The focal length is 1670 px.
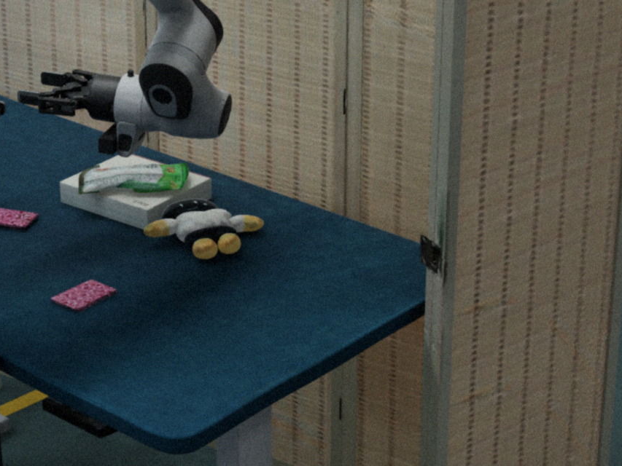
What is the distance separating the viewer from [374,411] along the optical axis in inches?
126.84

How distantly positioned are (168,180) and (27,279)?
335mm

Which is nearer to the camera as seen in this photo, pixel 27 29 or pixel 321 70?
pixel 321 70

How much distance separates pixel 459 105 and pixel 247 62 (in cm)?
76.8

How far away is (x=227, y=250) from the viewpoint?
2711 millimetres

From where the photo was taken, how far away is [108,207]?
284.9 cm

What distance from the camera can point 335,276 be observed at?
8.724 ft

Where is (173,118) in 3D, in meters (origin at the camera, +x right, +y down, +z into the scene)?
(-0.213, -0.178, 2.599)

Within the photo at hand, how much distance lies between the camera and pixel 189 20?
2.60 metres

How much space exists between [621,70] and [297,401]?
1.01 metres

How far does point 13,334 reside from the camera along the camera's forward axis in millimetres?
2480

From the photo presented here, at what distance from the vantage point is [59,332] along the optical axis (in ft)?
8.16

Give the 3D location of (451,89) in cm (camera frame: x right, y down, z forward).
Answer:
(19.9, -20.5, 238.0)

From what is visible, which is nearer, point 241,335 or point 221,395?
point 221,395

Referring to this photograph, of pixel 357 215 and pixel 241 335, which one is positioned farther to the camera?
pixel 357 215

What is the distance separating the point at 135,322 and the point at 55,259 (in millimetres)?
263

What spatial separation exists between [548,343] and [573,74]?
469mm

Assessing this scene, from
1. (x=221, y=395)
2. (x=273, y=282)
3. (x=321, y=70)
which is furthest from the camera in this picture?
(x=321, y=70)

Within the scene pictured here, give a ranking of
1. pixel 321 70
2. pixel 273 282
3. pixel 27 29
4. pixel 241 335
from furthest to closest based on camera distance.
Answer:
pixel 27 29 → pixel 321 70 → pixel 273 282 → pixel 241 335

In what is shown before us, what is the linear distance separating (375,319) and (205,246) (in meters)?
0.33

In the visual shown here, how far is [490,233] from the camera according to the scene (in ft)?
8.52

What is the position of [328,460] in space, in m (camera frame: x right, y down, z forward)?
(0.035, 0.453, 3.325)

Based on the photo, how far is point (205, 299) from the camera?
258.4 cm
